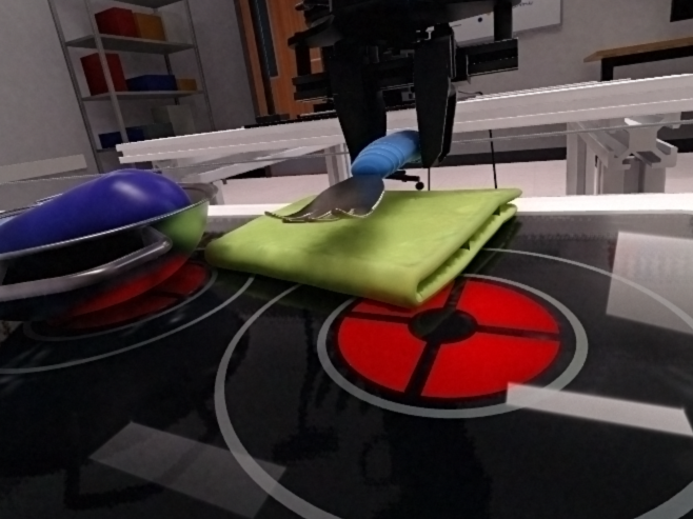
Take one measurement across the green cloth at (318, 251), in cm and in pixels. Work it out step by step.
Physical size ≈ 10.2 cm
Endpoints: (204, 254), (481, 248)
Size in the image = √((481 − 204)² + (254 − 248)²) = 277 px
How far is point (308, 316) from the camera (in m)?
0.112
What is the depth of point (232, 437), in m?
0.072
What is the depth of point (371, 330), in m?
0.101
